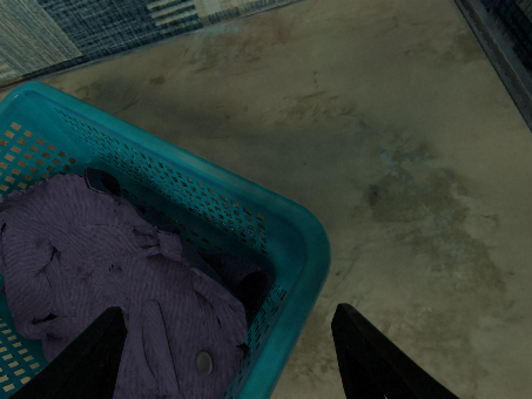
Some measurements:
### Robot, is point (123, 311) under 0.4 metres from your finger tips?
Yes

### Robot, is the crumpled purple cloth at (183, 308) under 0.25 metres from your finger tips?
Yes

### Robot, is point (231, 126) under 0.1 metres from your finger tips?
No

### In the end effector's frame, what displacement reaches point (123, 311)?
Left: 0.092 metres, down: 0.123 metres, forward: 0.103 metres

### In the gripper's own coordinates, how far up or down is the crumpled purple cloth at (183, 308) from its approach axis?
Down: 0.101 metres

